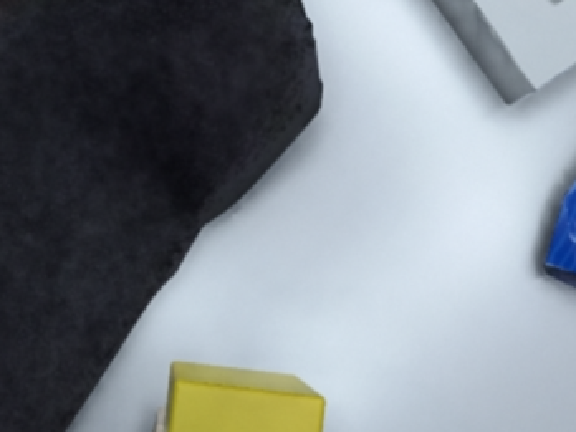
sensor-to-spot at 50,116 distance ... 24.4 centimeters
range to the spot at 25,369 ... 24.0 centimeters
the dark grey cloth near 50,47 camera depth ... 24.6 centimeters
